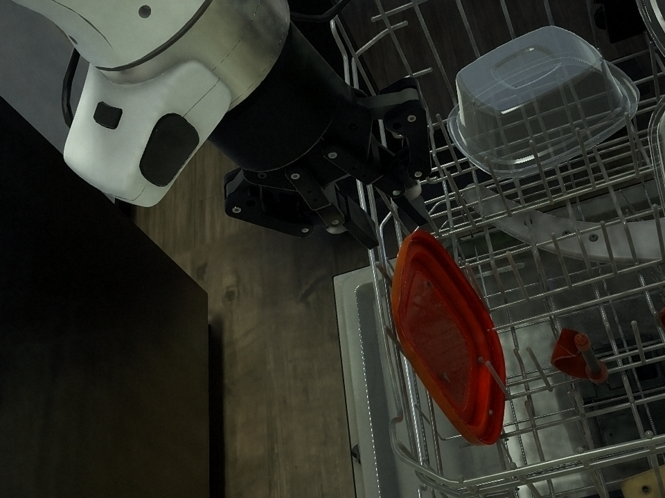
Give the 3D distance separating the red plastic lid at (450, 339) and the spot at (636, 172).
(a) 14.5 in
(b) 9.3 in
(b)
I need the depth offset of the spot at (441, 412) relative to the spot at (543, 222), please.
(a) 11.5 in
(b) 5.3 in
(a)
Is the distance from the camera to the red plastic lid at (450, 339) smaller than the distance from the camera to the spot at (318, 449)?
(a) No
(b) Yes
(b)
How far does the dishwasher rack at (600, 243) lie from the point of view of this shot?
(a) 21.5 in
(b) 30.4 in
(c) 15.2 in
(b)
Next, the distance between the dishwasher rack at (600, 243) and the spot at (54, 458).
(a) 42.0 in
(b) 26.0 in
(b)
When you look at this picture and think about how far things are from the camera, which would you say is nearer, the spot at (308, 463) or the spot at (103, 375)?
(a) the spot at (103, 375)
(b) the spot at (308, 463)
(a)
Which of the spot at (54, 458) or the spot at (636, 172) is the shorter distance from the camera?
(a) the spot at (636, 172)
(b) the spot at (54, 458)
(a)
